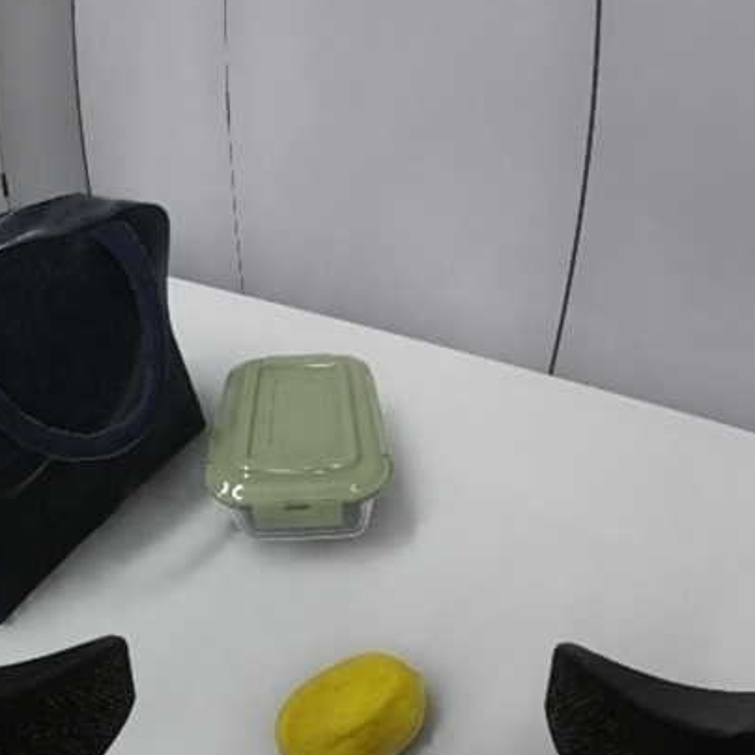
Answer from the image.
Prompt: The green lid at (327,427) sits on which side of the fingers, left or right?
Response: left

Prompt: Is point (634,542) leftward or rightward of the gripper?
Response: right

Prompt: What is the lateral distance, with direction, from the gripper tips to point (77,212)? Measure in cm. A rough figure will do.
Response: left by 15 centimeters

Prompt: How far away along the pointing direction is the green lid at (327,427) from the gripper fingertips? Measure in cm. A rough figure will do.
Response: 18 centimeters

Prompt: how much further does the gripper need to advance to be level with the yellow fruit at (350,696)
Measure in cm. A rough figure will do.
Response: 6 centimeters

Prompt: Is the gripper lined up with the yellow fruit at (350,696) to within 2 centimeters? True or false?
Response: false

Prompt: Compute the up-down displacement of point (77,212) from the gripper's pointing axis in the gripper frame. Measure in cm. A rough figure will do.
Response: up by 17 centimeters

Prompt: In the direction the gripper is pointing, how far off is point (77,212)? Measure in cm. A rough figure will do.
Response: 12 centimeters

